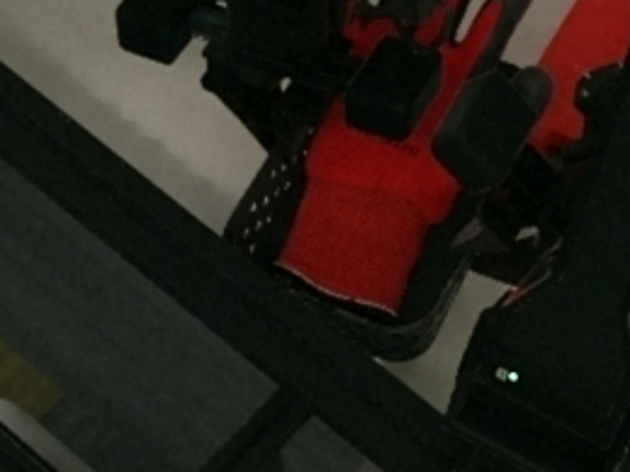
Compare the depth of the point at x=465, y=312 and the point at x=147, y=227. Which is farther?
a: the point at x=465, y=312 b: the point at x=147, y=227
a: the point at x=465, y=312
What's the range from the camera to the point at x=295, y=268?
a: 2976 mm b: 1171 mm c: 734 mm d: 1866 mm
b: 1171 mm
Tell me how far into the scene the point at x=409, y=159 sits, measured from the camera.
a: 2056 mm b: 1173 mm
b: 1173 mm
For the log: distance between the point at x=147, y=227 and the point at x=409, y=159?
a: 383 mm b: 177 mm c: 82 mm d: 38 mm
b: 177 mm
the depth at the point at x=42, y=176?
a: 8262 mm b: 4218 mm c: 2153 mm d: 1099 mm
d: 1099 mm
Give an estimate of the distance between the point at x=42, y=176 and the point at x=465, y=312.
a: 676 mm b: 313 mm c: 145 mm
b: 313 mm
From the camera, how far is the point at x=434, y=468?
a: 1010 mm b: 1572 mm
a: 1010 mm
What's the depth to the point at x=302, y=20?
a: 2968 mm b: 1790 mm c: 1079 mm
c: 1079 mm
